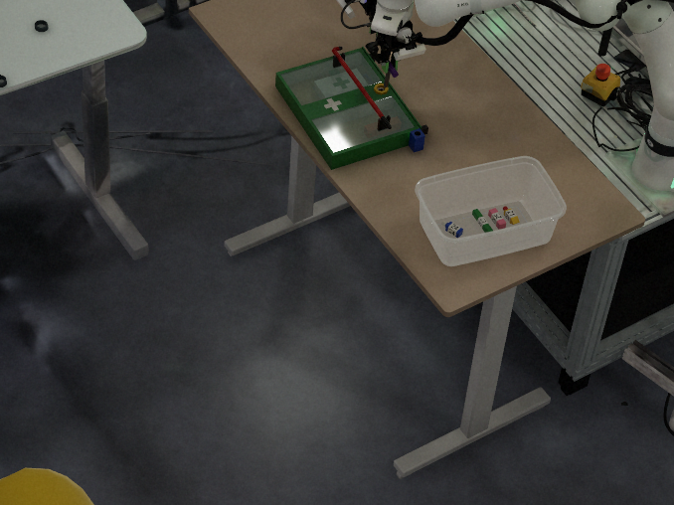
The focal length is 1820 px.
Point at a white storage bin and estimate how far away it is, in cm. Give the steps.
Position in the image: (451, 203)
Edge pixels: (422, 226), (559, 192)
Apparent size = sqrt((559 - 422)**2 + (226 - 192)**2) = 141 px
Physical size ~ 33.4 cm
Distance from the camera = focal length * physical size / apparent size = 1820 * 33.4 / 141 = 431.1 cm
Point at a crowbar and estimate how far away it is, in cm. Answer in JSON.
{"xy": [382, 117], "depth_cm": 446.8}
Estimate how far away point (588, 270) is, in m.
4.786
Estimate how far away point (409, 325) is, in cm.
527.1
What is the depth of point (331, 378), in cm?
511.8
